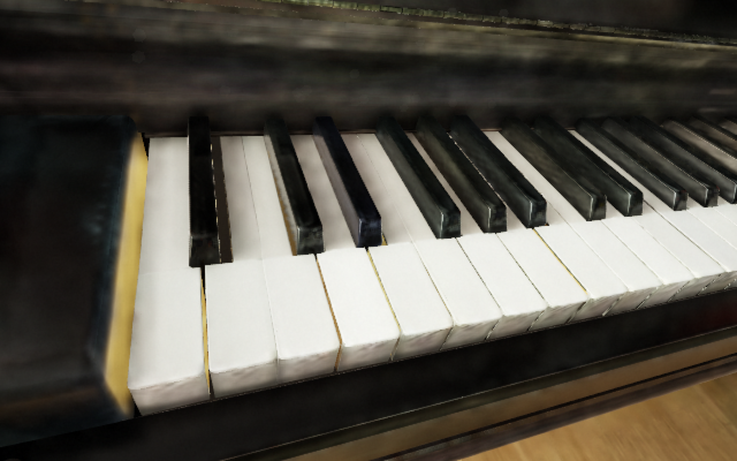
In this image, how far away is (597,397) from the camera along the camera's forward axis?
0.713 ft

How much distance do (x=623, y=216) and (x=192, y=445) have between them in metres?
0.25

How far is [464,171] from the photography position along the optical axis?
229mm

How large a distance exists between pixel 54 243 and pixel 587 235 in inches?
9.52

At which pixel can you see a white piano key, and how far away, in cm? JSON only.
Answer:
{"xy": [171, 304], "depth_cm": 15.1}

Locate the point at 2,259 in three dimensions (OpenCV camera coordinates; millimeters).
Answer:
(-123, 10, 140)

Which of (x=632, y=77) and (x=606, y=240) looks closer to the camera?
(x=606, y=240)

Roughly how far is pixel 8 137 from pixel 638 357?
1.011 feet

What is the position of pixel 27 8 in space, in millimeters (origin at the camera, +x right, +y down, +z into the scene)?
(-147, -96, 179)

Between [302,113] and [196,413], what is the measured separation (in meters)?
0.17

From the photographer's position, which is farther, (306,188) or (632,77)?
(632,77)

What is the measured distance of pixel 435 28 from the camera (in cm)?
23.5

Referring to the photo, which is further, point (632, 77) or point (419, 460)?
point (632, 77)

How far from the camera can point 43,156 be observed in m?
0.18

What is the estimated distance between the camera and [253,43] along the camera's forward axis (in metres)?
0.22

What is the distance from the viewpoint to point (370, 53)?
0.24 metres

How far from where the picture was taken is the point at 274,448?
14.2cm

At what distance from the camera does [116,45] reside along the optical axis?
0.660 ft
